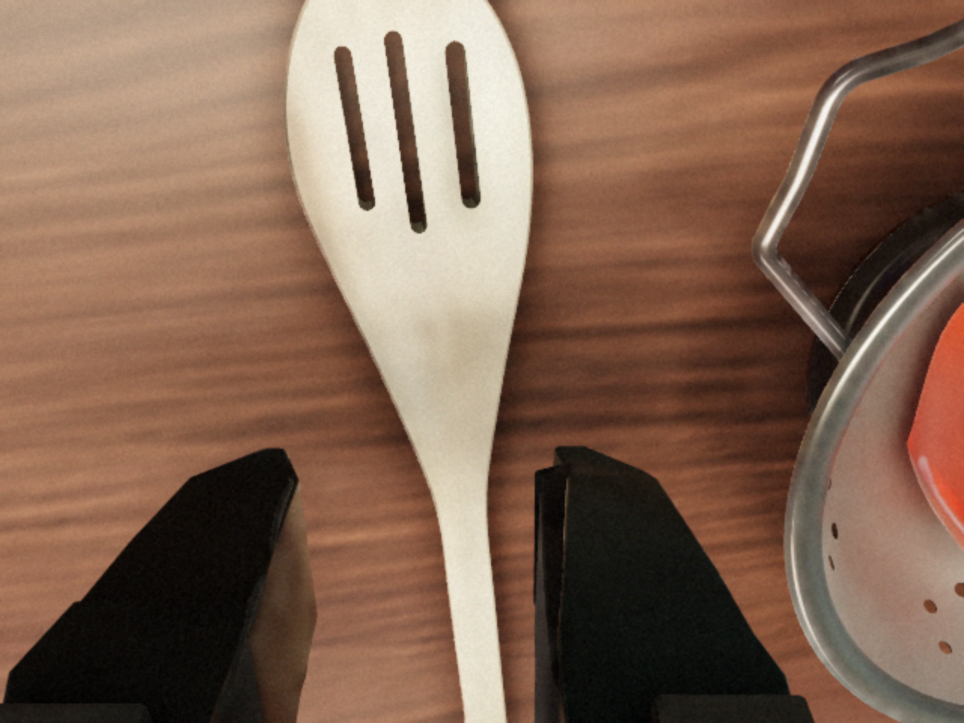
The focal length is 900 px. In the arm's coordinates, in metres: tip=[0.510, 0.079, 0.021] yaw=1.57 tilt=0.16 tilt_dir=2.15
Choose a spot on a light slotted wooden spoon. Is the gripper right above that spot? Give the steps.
Light slotted wooden spoon: at (417, 280)
Spot straight below the gripper: (404, 378)
Offset right in the picture: about 0.002 m
Offset up in the picture: about 0.016 m
Picture right, in the arm's axes = (cos(yaw), sin(yaw)) = (cos(1.57), sin(1.57)) = (0.001, 1.000)
Picture up, in the arm's axes = (-sin(yaw), cos(yaw)) = (-1.000, 0.001)
Move = offset right * picture right + offset up * picture up = 0.002 * (0.001, 1.000) + 0.016 * (-1.000, 0.001) = (-0.016, 0.002) m
Goal = tip + move = (0.510, 0.079) + (-0.016, 0.002) = (0.494, 0.081) m
Distance to move = sqrt((-0.016)^2 + 0.002^2) = 0.016 m
Lined up (within 0.02 m)? 0.016 < 0.02, so yes
